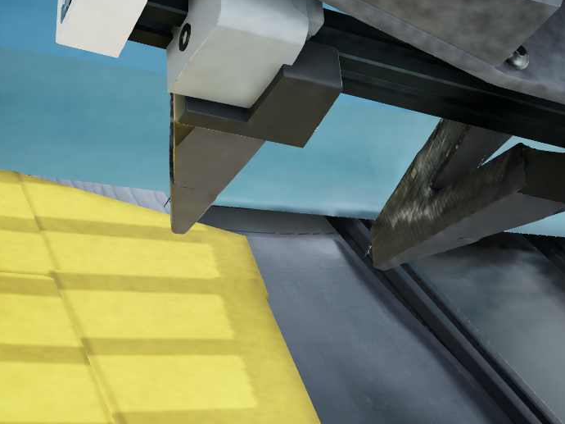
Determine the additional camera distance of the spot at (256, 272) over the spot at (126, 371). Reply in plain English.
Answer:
Estimated 6.2 cm.
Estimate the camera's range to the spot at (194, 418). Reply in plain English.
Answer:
Its depth is about 23.3 cm.
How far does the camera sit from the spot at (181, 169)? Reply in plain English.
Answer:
Somewhere near 21.6 cm.
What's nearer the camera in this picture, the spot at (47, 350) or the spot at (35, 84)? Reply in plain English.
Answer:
The spot at (47, 350) is closest.
